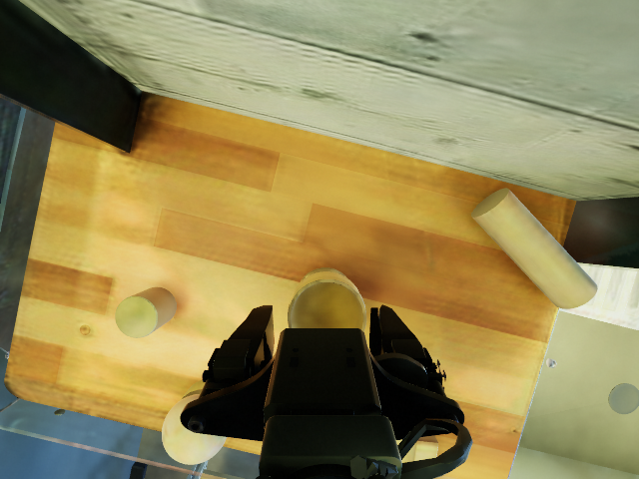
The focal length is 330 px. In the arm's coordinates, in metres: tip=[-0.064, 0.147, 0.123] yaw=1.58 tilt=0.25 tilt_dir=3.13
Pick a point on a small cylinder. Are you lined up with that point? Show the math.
Small cylinder: at (132, 319)
Where the gripper would land: (320, 305)
Offset right in the picture ≈ -0.124 m
Offset up in the picture ≈ -0.010 m
Picture right, in the arm's axes = (cos(yaw), sin(yaw)) = (cos(1.58), sin(1.58)) = (-0.009, 1.000)
Picture up, in the arm's axes = (-sin(yaw), cos(yaw)) = (-1.000, -0.009)
Move = offset right · picture right + offset up · picture up = -0.124 · (-0.009, 1.000) + (-0.010) · (-1.000, -0.009) = (0.011, -0.124) m
New position = tip + move = (-0.064, 0.147) + (0.011, -0.124) = (-0.053, 0.023) m
Distance to move = √(0.011² + (-0.124)²) = 0.124 m
Lined up (within 0.02 m)? 0.124 ≥ 0.02, so no
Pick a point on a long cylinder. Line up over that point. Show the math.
Long cylinder: at (566, 286)
Where the gripper would land: (320, 305)
Offset right in the picture ≈ 0.163 m
Offset up in the picture ≈ 0.010 m
Picture right, in the arm's axes = (cos(yaw), sin(yaw)) = (cos(1.58), sin(1.58)) = (-0.009, 1.000)
Picture up, in the arm's axes = (-sin(yaw), cos(yaw)) = (-1.000, -0.009)
Move = offset right · picture right + offset up · picture up = 0.163 · (-0.009, 1.000) + 0.010 · (-1.000, -0.009) = (-0.011, 0.163) m
New position = tip + move = (-0.064, 0.147) + (-0.011, 0.163) = (-0.075, 0.310) m
Distance to move = √((-0.011)² + 0.163²) = 0.163 m
Lined up before the move (within 0.02 m)? 0.163 ≥ 0.02, so no
